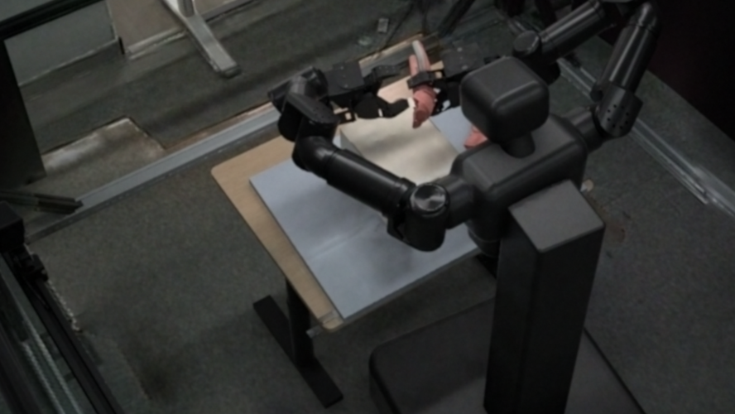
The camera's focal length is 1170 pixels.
The straight-line distance between the surface at column 114, row 287 and the surface at column 363, row 329 is 0.78 m.
Of the two, the surface at column 434, row 10 and the surface at column 363, row 329, the one nearest the camera is the surface at column 363, row 329.
The surface at column 471, row 139 lies at roughly 2.99 m from the camera.
The distance from the surface at column 412, row 361 to the surface at column 205, row 281 is 0.81 m.
Taking depth into account, the surface at column 714, row 19 and the surface at column 434, row 10 are 1.21 m apart.
